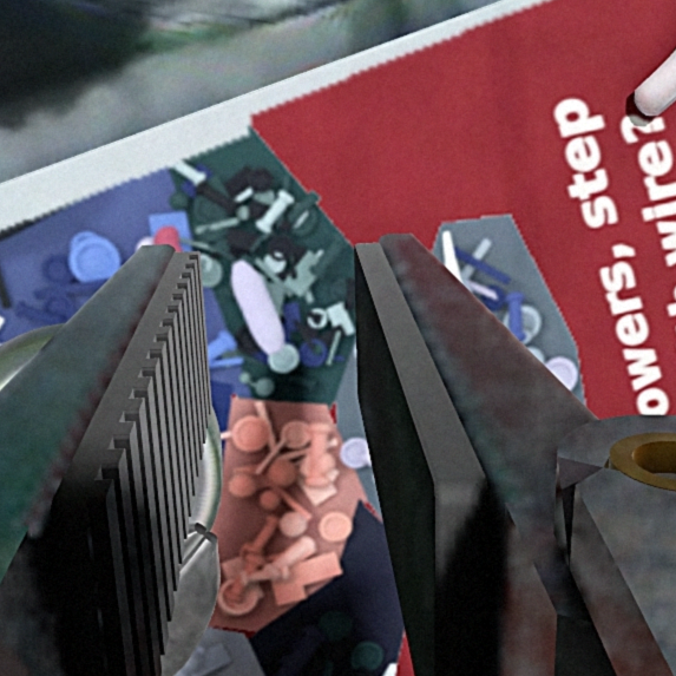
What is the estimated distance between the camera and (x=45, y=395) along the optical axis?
6.4 cm

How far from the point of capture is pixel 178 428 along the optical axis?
83mm

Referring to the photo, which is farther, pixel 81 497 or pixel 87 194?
pixel 87 194

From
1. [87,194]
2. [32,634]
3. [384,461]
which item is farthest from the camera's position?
[87,194]

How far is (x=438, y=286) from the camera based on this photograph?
87 mm

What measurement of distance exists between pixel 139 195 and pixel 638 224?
0.306 feet

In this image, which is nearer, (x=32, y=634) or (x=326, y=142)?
(x=32, y=634)

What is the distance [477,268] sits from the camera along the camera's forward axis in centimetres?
17.4

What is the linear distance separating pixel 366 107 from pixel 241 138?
2.3 centimetres

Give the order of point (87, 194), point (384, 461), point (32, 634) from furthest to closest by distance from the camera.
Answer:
1. point (87, 194)
2. point (384, 461)
3. point (32, 634)

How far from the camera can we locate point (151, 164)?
161mm

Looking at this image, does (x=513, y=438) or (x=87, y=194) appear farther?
(x=87, y=194)

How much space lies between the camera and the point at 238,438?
17.7cm

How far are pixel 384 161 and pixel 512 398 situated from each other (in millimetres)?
112

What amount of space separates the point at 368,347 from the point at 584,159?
9.4 centimetres

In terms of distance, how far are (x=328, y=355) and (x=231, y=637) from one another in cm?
6.2

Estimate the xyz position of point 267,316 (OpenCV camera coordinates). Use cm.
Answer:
(-1.3, -0.4, 17.1)

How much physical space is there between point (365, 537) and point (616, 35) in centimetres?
10.6

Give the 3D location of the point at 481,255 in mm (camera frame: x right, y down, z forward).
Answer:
(27, -16, 174)

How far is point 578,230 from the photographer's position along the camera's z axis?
0.175m

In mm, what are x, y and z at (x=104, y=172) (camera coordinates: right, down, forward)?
(-41, -29, 160)

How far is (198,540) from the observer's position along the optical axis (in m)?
0.155

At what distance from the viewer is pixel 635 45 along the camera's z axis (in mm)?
168
